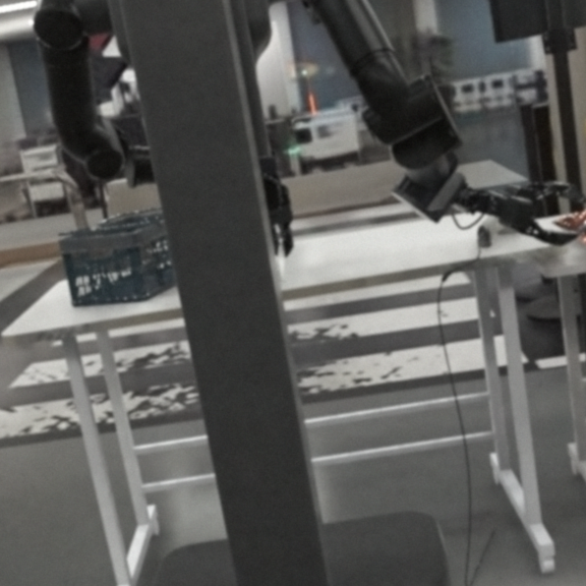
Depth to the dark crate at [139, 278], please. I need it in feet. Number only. 7
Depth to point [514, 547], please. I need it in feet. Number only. 8
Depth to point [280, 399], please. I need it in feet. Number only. 5
